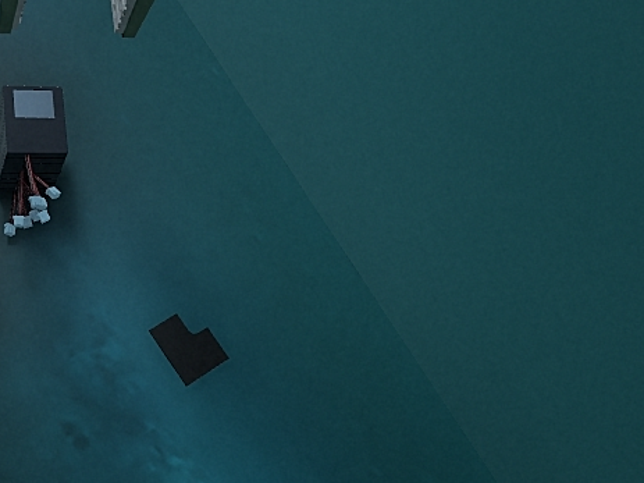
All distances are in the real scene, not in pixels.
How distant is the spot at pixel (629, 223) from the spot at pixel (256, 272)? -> 19.9 centimeters
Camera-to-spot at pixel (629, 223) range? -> 59.2 centimeters
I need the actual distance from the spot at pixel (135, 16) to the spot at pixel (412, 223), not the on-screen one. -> 19.7 centimeters
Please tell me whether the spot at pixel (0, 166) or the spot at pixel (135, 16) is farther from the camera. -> the spot at pixel (0, 166)
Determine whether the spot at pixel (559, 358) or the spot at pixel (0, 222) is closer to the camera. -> the spot at pixel (0, 222)
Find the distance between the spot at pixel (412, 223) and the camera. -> 54.5 centimeters
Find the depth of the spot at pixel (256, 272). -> 50.6 centimeters
